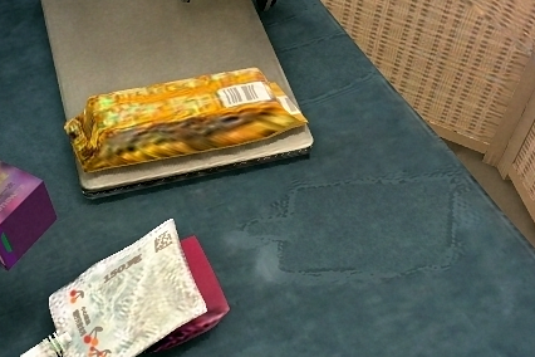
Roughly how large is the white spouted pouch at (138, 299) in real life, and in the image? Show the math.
Real size ≈ 14.3 cm
Endpoints: (50, 344), (209, 265)
Size in the image = √((209 − 50)² + (344 − 265)²) = 178 px
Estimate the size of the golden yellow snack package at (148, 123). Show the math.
Real size ≈ 20.2 cm
Endpoints: (70, 138), (288, 98)
Size in the image = √((288 − 70)² + (138 − 98)²) = 222 px
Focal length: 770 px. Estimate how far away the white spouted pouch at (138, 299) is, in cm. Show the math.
Depth = focal length × real size / size in the image = 770 × 14.3 / 178 = 61.9 cm
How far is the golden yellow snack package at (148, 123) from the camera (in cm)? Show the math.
Depth = focal length × real size / size in the image = 770 × 20.2 / 222 = 70.1 cm
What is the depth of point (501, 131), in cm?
160.7
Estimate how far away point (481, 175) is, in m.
1.68
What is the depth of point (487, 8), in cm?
141.0
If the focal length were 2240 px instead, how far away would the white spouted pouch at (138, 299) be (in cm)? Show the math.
Depth = focal length × real size / size in the image = 2240 × 14.3 / 178 = 180.0 cm
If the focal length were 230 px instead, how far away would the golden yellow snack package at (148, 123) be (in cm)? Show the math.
Depth = focal length × real size / size in the image = 230 × 20.2 / 222 = 20.9 cm
